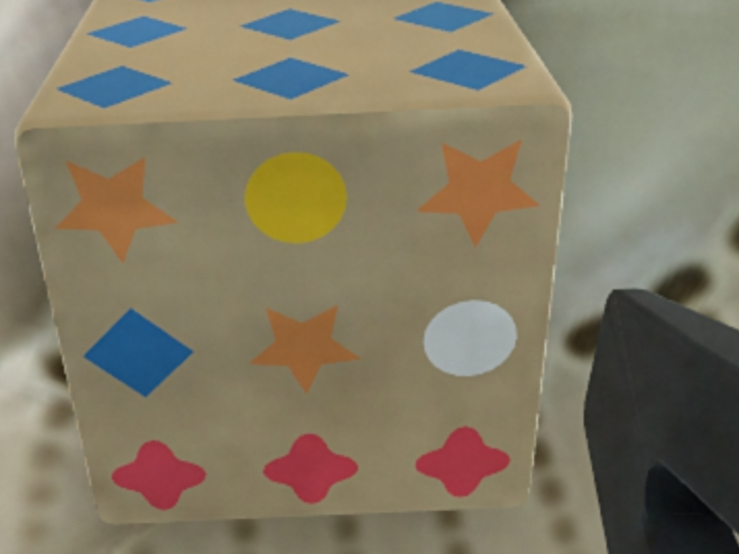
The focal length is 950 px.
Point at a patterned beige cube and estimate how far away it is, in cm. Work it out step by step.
Location: (255, 259)
Edges: (39, 254), (558, 231)
Size in pixels = sqrt((558 - 39)**2 + (254 - 231)**2) = 520 px
Actual size ~ 5.4 cm
Distance = focal length * actual size / size in pixels = 950 * 5.4 / 520 = 9.9 cm
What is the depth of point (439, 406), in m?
0.112
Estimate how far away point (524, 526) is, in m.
0.161
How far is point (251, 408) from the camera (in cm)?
11.2
